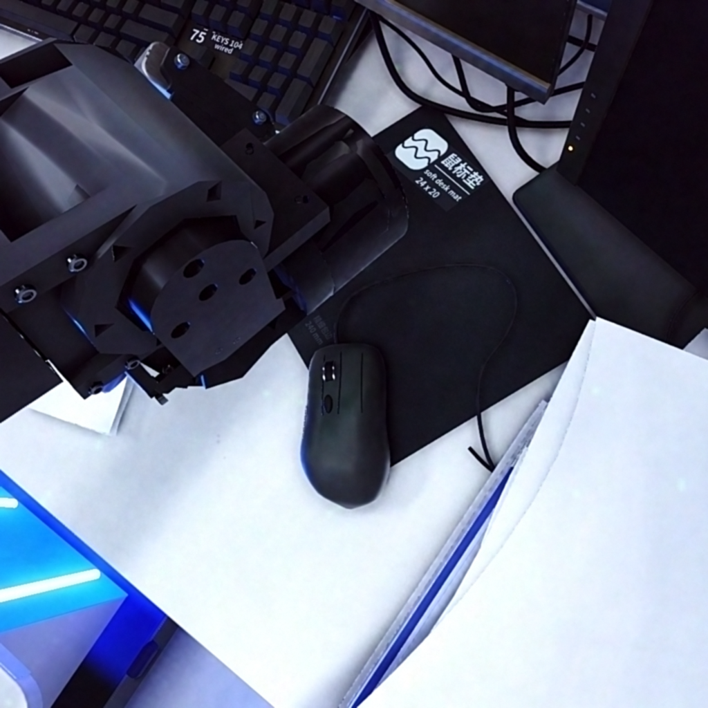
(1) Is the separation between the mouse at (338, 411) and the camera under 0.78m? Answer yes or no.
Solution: yes
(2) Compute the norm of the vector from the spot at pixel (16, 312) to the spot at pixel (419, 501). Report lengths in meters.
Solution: 0.365
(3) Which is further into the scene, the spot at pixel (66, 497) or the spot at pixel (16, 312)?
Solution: spot at pixel (66, 497)
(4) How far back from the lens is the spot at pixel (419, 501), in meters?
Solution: 0.460
